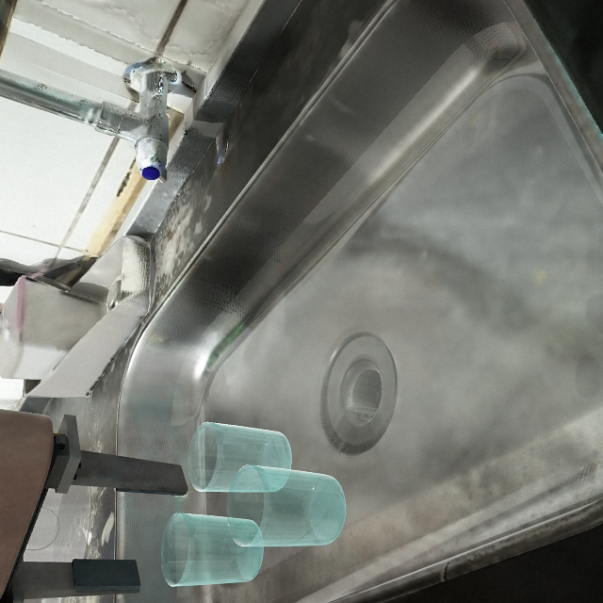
What depth does the camera see the faucet fitting at pixel column 146, row 155 at?
0.532 meters
Is the steel sink at pixel column 247, row 228 further back in the scene than the glass at pixel column 260, row 505? Return a boolean.
True
Give the depth of the surface at column 480, row 553 relative to the camera.
0.269 meters
Is the distance from the camera to the surface at column 71, row 380 smaller than the distance from the camera to the chrome tap at pixel column 38, row 94? Return a boolean.
False
Depth reading at the light grey sink caddy at pixel column 117, row 325?
0.698 meters
Kindly provide the distance between the faucet fitting at pixel column 146, row 155 and the glass at pixel column 260, row 505.
0.291 meters
From this vantage point, how far off is the surface at column 25, row 466?
0.340 meters
